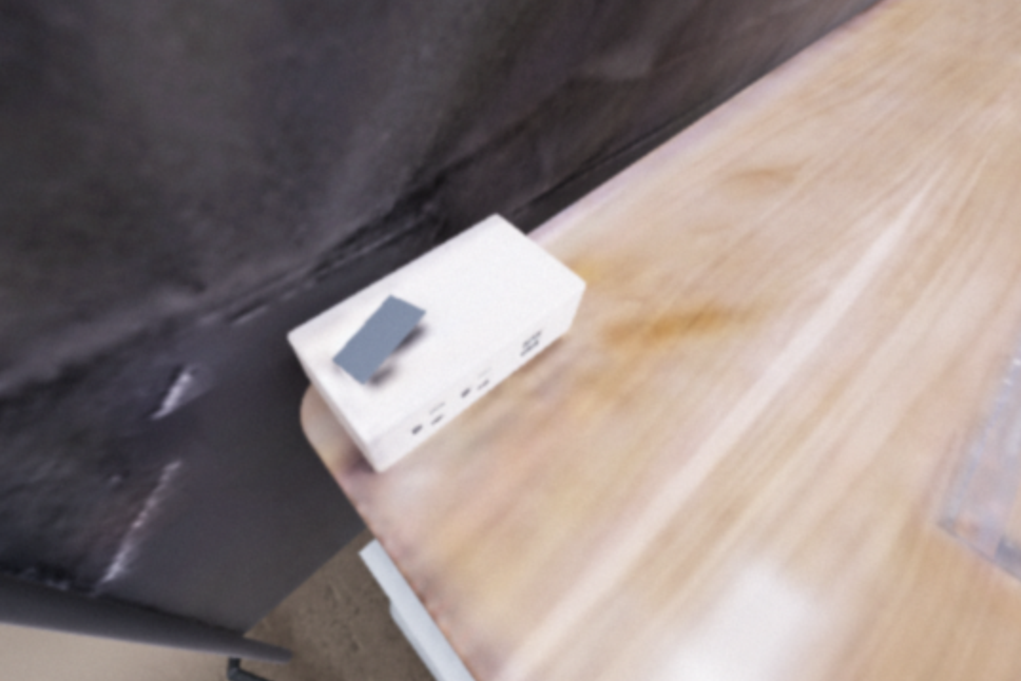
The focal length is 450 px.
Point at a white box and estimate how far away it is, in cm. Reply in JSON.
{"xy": [445, 352], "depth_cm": 20.9}
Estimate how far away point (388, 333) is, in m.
0.213
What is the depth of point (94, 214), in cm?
16.5
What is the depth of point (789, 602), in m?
0.196
